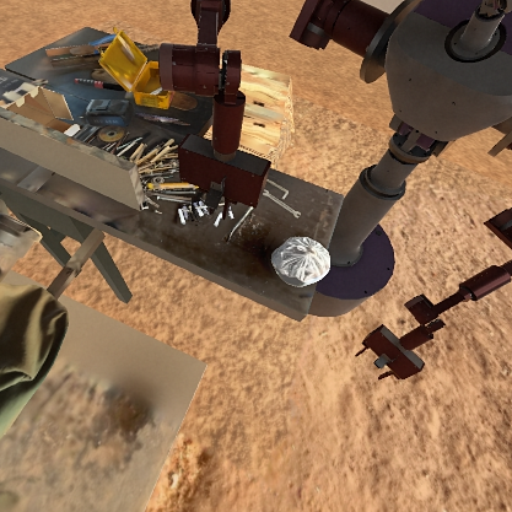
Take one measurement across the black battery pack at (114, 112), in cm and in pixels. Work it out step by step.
True size ≈ 12.6 cm
Edge pixels: (85, 112), (133, 112)
Apparent size = 133 - 85 = 48 px
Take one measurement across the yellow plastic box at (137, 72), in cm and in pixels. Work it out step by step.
True size ≈ 23.6 cm
Edge pixels: (110, 43), (168, 106)
Apparent size = √((168 - 110)² + (106 - 43)²) = 86 px
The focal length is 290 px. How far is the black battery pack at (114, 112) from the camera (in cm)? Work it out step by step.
Depth = focal length · true size / apparent size = 290 · 12.6 / 48 = 76.1 cm
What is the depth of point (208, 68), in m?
0.36
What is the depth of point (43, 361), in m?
0.56
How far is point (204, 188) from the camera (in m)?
0.56
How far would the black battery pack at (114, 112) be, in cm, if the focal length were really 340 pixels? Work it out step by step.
Depth = focal length · true size / apparent size = 340 · 12.6 / 48 = 89.2 cm
